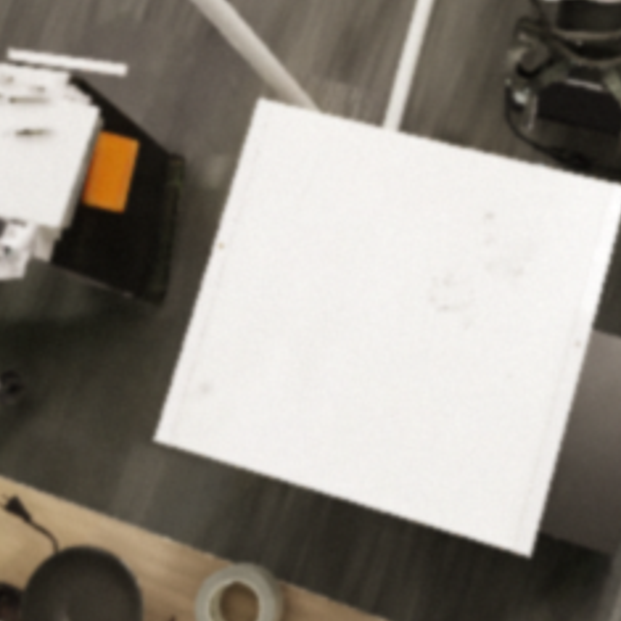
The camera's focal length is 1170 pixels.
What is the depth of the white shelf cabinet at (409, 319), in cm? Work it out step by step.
True size ~ 30.9 cm
Edge pixels: (210, 259), (578, 371)
Size in pixels = sqrt((578 - 210)**2 + (371 - 259)**2) = 385 px
Distance = focal length * true size / size in pixels = 1170 * 30.9 / 385 = 93.9 cm
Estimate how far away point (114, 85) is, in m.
2.535
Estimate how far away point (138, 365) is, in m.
2.416
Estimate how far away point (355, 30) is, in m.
2.468
